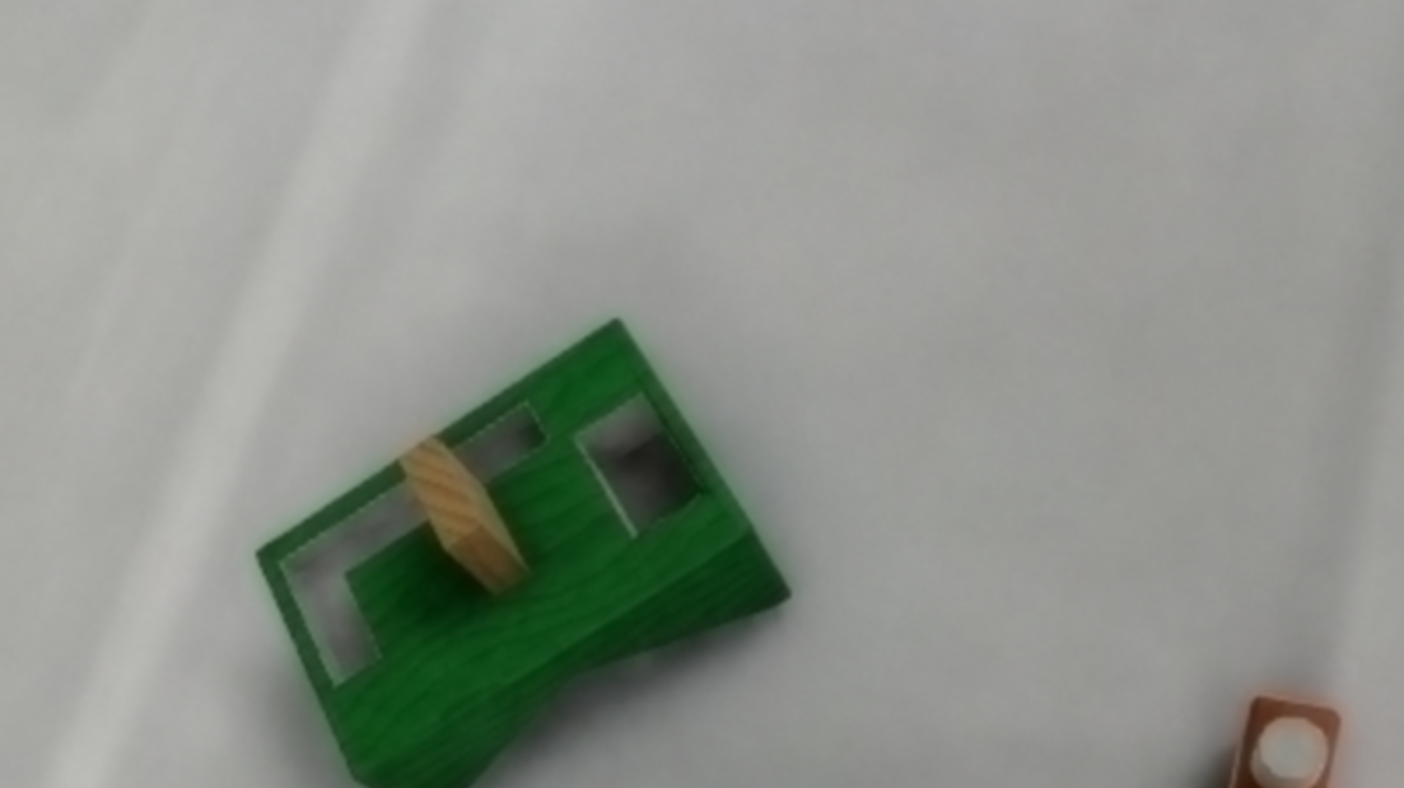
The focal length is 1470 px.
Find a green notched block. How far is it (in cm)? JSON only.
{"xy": [642, 516], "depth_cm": 29.2}
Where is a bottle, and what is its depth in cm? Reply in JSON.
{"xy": [1286, 730], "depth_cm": 22.6}
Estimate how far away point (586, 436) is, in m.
0.287
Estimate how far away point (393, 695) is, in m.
0.277
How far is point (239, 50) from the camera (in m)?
0.401
